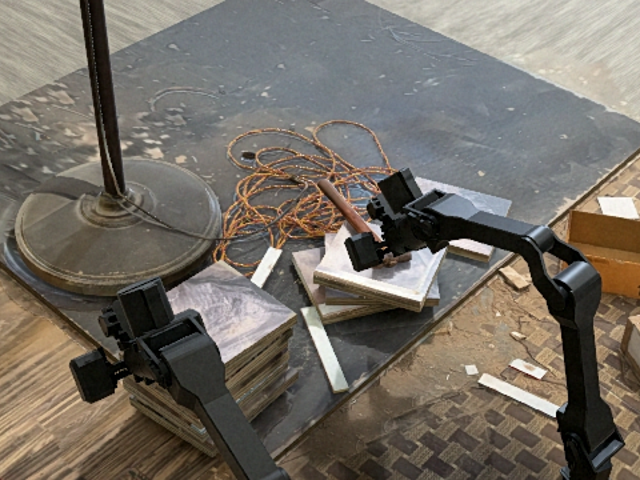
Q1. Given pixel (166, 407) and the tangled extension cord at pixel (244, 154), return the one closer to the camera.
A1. pixel (166, 407)

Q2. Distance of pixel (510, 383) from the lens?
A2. 6.3 feet

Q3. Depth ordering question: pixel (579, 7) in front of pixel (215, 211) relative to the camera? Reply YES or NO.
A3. NO

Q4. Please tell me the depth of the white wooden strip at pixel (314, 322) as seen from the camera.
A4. 6.5 feet

